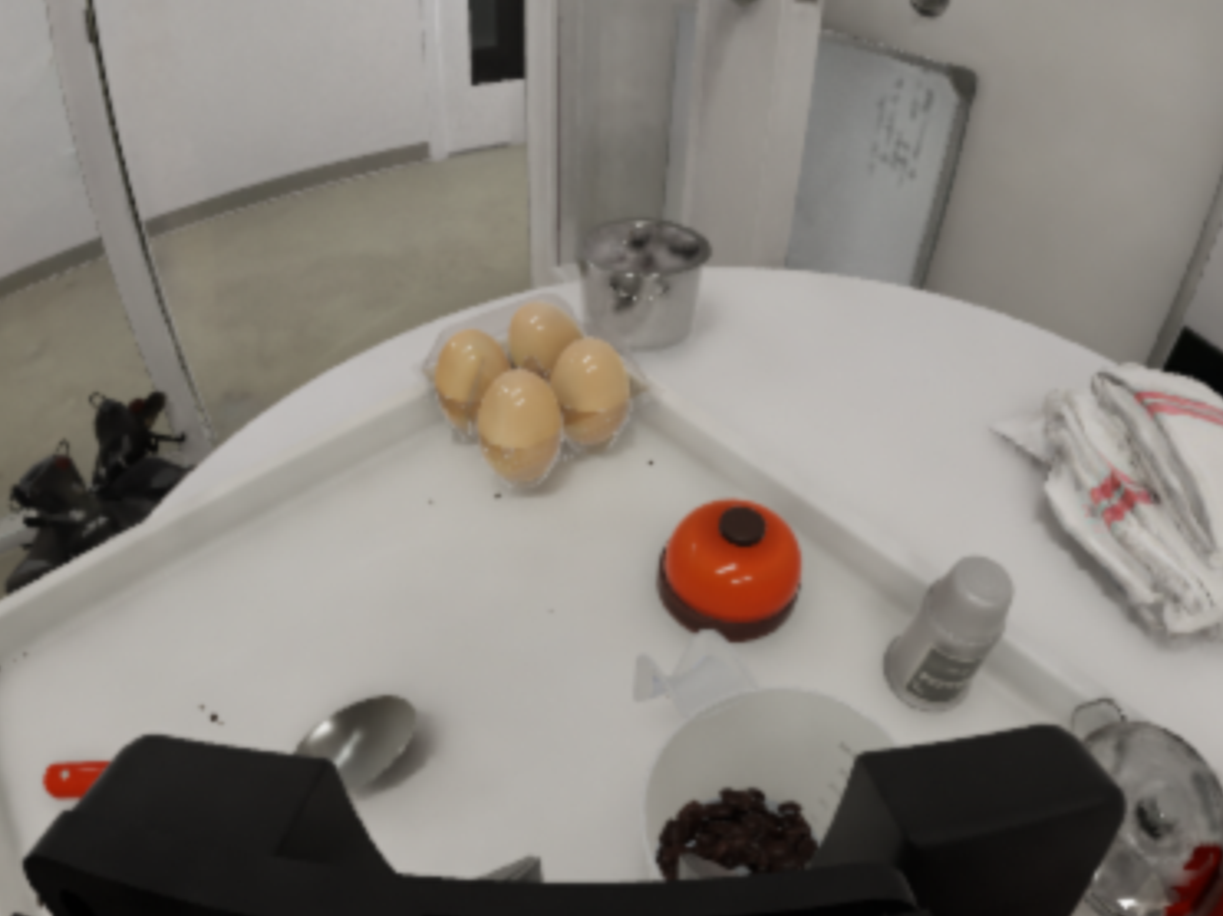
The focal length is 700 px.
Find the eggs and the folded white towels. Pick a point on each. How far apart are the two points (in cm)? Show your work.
Eggs: pixel (548, 360), depth ≈ 35.6 cm
Folded white towels: pixel (1082, 446), depth ≈ 35.6 cm
Gap in the image plane ≈ 31.4 cm
Depth gap = 35.6 − 35.6 = 0.0 cm
Total distance = √(gap in the image plane² + depth gap²) = √(31.4² + 0.0²) = 31.4 cm
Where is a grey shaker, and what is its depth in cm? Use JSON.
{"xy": [951, 644], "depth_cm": 25.7}
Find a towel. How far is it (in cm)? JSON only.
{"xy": [1218, 446], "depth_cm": 31.3}
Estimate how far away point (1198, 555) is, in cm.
28.7
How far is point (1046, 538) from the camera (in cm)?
37.2
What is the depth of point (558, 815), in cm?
25.1
